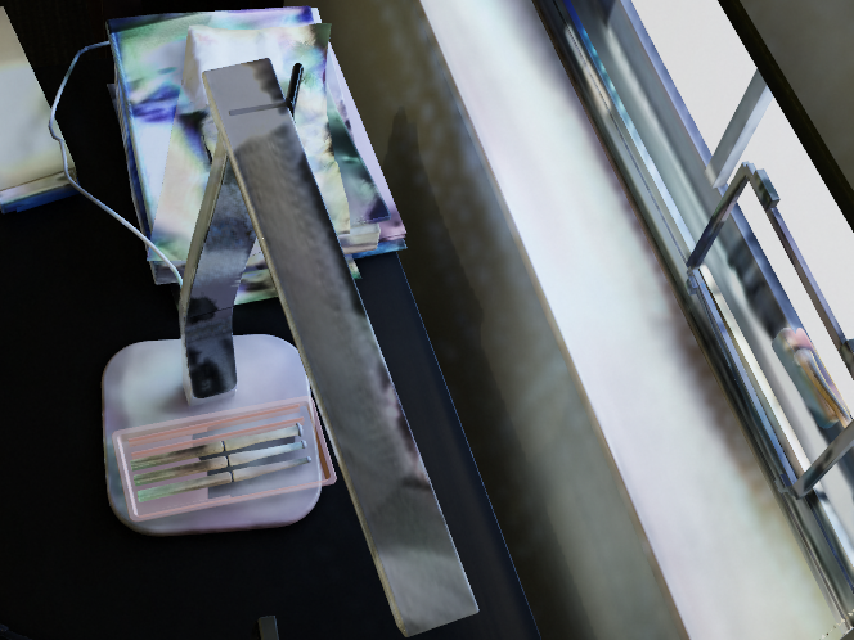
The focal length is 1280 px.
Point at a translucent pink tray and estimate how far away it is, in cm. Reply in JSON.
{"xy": [135, 442], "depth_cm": 106.8}
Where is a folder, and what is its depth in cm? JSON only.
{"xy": [157, 85], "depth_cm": 122.3}
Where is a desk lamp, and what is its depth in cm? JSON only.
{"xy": [250, 166], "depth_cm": 74.3}
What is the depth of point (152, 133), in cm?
119.5
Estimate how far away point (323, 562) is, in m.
1.047
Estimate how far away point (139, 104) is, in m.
1.209
